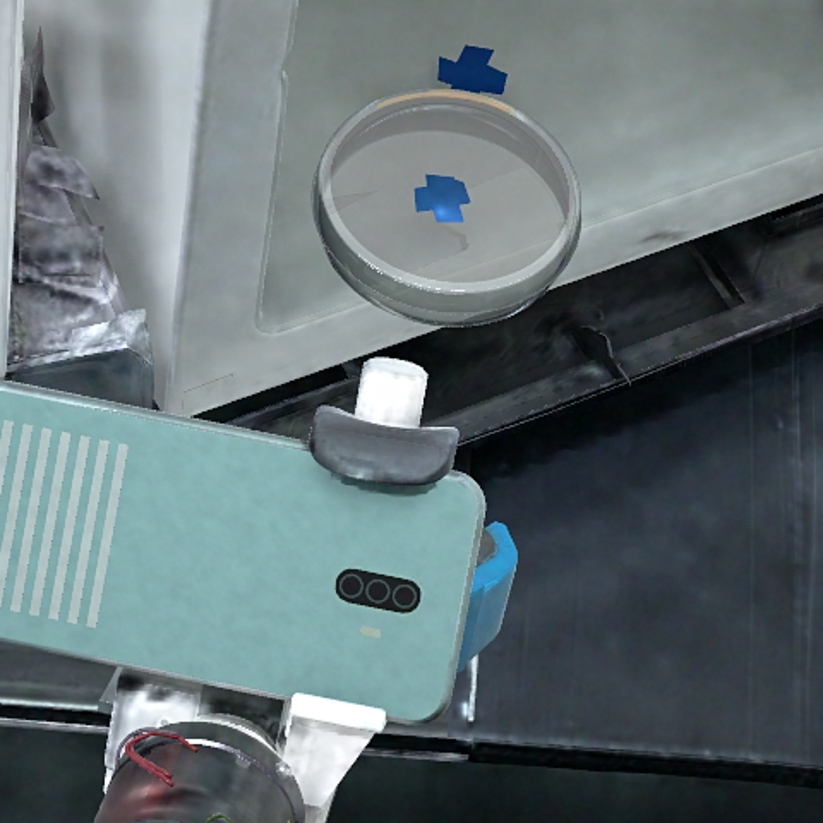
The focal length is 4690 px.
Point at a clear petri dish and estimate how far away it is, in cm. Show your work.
Pixel: (498, 179)
Edge pixels: (310, 202), (581, 202)
Size in the image = 581 − 310 = 271 px
True size ≈ 9.5 cm
Depth = focal length × true size ÷ size in the image = 4690 × 9.5 ÷ 271 = 164.4 cm
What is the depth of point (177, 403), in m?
1.63
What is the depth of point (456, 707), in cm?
162.6
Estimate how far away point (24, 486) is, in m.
1.34
